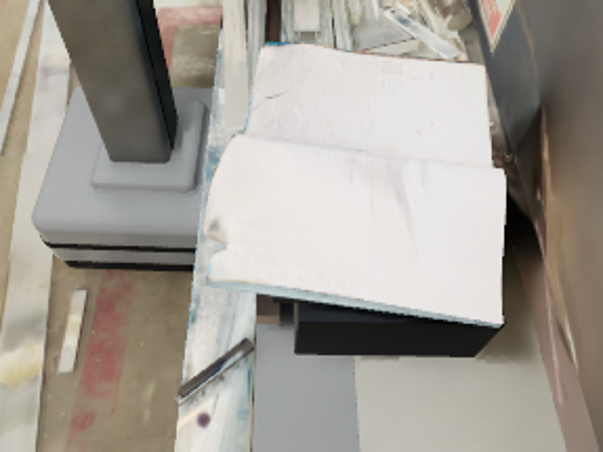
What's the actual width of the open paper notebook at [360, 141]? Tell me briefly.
I'd put it at 13.0 inches.
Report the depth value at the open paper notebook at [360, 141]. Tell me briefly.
Depth: 28.5 inches.
